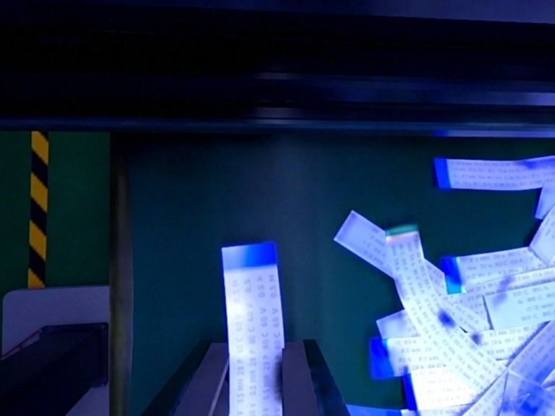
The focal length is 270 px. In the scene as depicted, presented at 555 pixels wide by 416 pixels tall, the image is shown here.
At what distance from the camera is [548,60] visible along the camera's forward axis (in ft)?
0.220

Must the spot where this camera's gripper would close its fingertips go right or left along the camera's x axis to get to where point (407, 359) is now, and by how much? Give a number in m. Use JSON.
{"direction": "right", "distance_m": 0.068}

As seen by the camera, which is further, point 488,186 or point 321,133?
point 488,186

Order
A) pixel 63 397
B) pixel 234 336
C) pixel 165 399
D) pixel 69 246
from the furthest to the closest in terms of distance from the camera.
pixel 69 246 → pixel 63 397 → pixel 234 336 → pixel 165 399

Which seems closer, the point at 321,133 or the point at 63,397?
the point at 321,133

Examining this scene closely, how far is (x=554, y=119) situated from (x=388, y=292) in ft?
0.316

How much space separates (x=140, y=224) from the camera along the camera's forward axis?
0.382 feet

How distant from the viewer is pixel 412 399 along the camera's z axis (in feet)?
0.401

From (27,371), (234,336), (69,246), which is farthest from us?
(69,246)

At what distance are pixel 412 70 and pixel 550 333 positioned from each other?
0.146 m

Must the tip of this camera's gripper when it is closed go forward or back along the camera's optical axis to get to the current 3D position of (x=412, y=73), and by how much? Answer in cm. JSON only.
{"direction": "back", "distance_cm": 2.6}

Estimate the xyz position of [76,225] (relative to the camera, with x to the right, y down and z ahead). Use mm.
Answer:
(-679, 60, 902)

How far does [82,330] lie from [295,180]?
1.022m

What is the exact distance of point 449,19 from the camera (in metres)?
0.054

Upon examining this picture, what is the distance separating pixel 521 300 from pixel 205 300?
14.8 cm

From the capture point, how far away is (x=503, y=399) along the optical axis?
12.1 cm

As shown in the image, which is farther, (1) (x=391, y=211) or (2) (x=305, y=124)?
(1) (x=391, y=211)

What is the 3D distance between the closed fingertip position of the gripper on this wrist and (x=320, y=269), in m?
0.051

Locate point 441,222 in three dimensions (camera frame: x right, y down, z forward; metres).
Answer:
(0.081, 0.007, 0.132)

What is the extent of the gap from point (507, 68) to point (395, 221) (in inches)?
2.88

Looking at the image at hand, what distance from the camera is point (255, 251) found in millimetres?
91

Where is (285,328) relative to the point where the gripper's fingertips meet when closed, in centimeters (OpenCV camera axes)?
(1.0, -0.1, 3.1)

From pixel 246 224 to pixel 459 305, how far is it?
0.359 ft

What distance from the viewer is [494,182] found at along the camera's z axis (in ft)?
0.437

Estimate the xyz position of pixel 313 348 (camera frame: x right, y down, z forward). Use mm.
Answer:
(12, 45, 86)

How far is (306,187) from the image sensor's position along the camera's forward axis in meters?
0.125

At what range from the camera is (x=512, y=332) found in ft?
0.418
